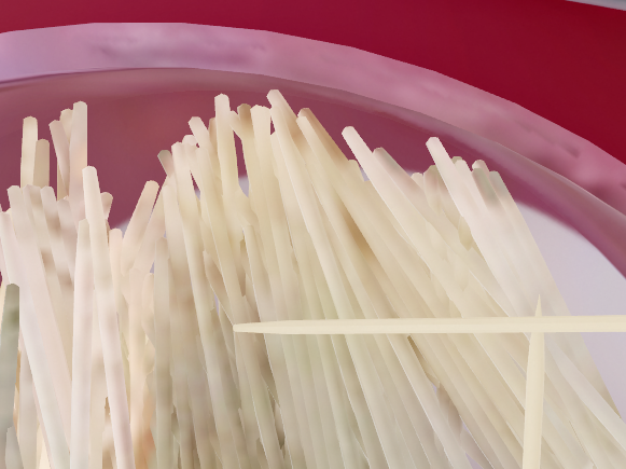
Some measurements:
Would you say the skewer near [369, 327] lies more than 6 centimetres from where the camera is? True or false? True
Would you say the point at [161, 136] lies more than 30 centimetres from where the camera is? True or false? False
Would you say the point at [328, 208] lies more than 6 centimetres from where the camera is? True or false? True
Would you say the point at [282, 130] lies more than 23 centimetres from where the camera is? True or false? False
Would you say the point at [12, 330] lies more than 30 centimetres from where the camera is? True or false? False
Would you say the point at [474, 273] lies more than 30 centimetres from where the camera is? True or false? False
